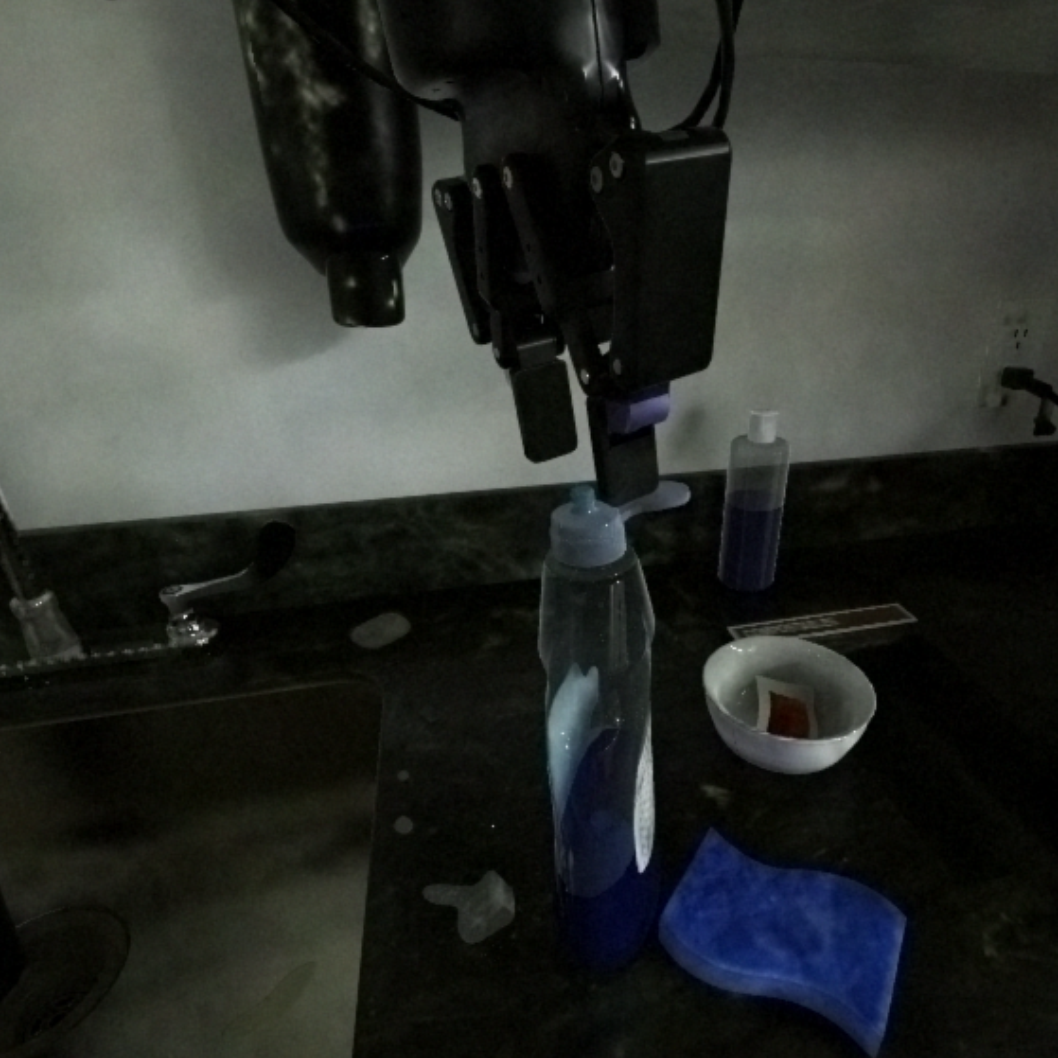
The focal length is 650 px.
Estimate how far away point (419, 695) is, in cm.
52.5
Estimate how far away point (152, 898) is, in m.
0.526
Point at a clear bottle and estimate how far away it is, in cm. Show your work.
Pixel: (748, 502)
Edges: (744, 590), (761, 443)
Size in the image = √((761 - 744)² + (590 - 443)²) = 148 px
True size ≈ 15.2 cm
Depth = focal length × true size / size in the image = 650 × 15.2 / 148 = 66.8 cm
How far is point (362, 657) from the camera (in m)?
0.571
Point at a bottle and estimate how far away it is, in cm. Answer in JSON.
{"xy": [602, 640], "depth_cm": 25.1}
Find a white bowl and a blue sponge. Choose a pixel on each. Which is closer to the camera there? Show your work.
White bowl: pixel (812, 663), depth ≈ 49.9 cm
Blue sponge: pixel (775, 952), depth ≈ 32.1 cm
Compare the depths: 32.1 < 49.9
Closer to the camera: blue sponge
